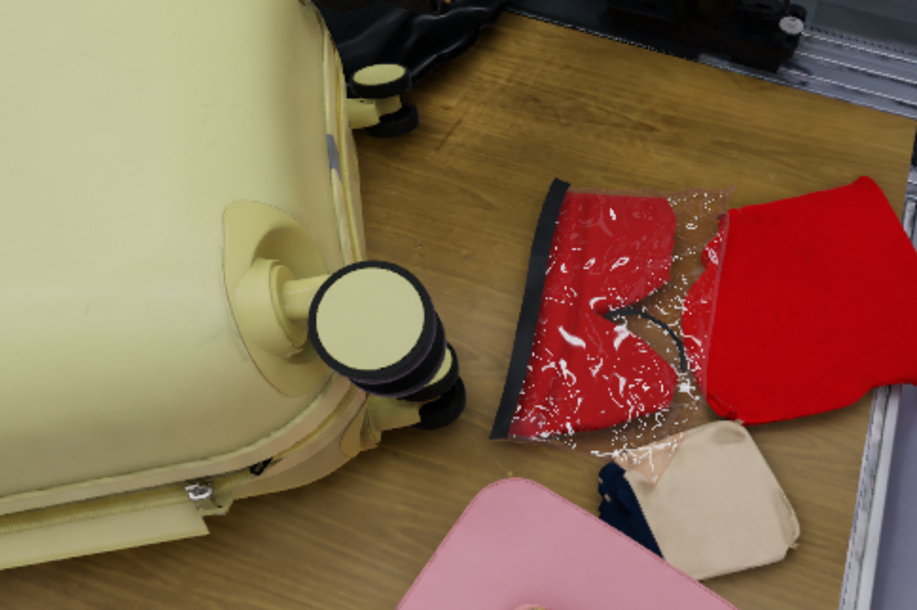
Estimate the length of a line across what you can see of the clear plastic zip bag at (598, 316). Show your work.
Physical span ≈ 15.1 cm
Opposite edges: (523, 300), (710, 341)
Span in pixels = √((710 − 523)² + (341 − 300)²) = 191 px
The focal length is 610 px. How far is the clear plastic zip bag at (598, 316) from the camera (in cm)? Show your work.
Depth = focal length × physical span ÷ span in pixels = 610 × 15.1 ÷ 191 = 48.2 cm
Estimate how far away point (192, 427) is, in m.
0.28
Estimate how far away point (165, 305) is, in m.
0.25
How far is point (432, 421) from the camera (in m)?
0.45
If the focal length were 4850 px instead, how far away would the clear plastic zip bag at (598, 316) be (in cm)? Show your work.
Depth = focal length × physical span ÷ span in pixels = 4850 × 15.1 ÷ 191 = 383.4 cm
